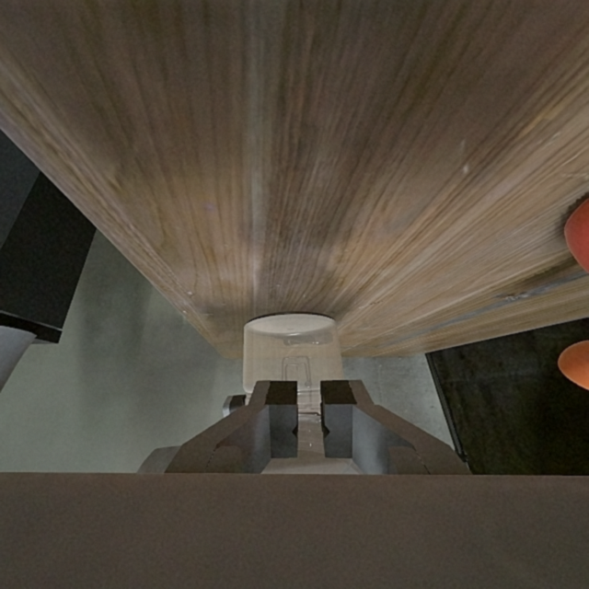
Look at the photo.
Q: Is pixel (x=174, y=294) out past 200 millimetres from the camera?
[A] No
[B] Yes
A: [B] Yes
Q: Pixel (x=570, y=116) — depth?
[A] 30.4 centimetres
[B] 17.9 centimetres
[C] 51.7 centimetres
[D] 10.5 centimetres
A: [D] 10.5 centimetres
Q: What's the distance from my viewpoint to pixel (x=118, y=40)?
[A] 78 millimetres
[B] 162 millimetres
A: [A] 78 millimetres
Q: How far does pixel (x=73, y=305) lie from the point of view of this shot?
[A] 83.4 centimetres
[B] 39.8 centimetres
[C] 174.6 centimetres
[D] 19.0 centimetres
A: [A] 83.4 centimetres
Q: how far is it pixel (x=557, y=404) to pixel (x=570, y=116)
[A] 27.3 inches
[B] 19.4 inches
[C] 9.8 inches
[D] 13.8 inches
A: [A] 27.3 inches
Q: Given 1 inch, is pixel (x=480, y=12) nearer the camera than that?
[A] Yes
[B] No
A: [B] No
